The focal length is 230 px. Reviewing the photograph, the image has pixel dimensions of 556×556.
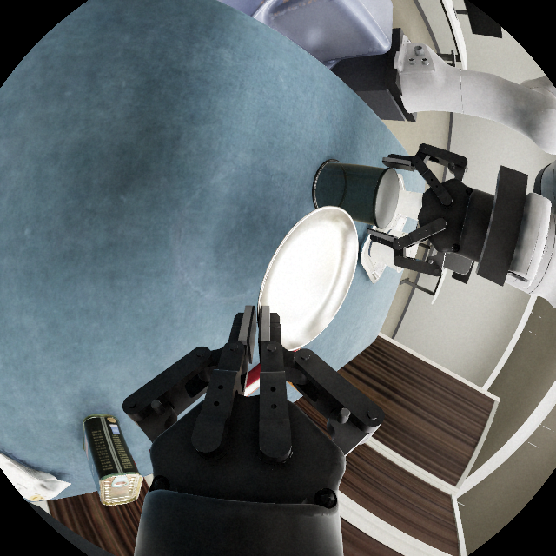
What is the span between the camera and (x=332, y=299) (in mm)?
257

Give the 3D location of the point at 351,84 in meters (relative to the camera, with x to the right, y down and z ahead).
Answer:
(0.174, -0.457, 0.395)

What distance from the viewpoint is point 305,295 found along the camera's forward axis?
22.1 cm

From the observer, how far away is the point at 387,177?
0.806ft

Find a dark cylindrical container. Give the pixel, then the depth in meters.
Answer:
(380, 189), 0.243 meters

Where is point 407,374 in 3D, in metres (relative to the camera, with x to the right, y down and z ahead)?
(0.664, 0.499, 0.995)

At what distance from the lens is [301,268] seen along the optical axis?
199mm

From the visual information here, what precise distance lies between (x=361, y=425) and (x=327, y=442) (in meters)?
0.018

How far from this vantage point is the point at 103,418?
0.630 ft

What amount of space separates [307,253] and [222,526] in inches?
7.42

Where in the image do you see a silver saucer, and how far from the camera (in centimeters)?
(315,247), 20.3 centimeters

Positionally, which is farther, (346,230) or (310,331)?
(310,331)

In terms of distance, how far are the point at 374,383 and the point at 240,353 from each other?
113.9 cm

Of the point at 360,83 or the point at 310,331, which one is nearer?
the point at 310,331

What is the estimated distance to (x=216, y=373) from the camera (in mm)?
102

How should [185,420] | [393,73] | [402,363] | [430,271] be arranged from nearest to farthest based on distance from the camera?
1. [185,420]
2. [430,271]
3. [393,73]
4. [402,363]

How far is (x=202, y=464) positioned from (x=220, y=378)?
0.137 ft

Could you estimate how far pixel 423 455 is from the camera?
666mm

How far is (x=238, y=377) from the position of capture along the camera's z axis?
0.107 metres
